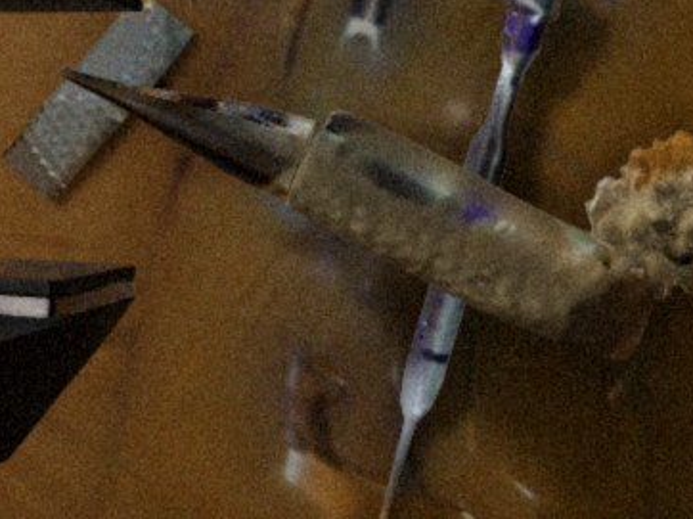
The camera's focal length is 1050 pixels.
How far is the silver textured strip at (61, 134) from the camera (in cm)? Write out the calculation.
True size ≈ 1.5 cm
Edges: (36, 112), (89, 159)
Size in pixels = √((89 - 36)² + (159 - 112)²) = 71 px
Distance from the camera = focal length · true size / size in pixels = 1050 · 1.5 / 71 = 22.2 cm
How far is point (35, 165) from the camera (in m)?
0.22
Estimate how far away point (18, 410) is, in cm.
13.2
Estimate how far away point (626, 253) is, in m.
0.18
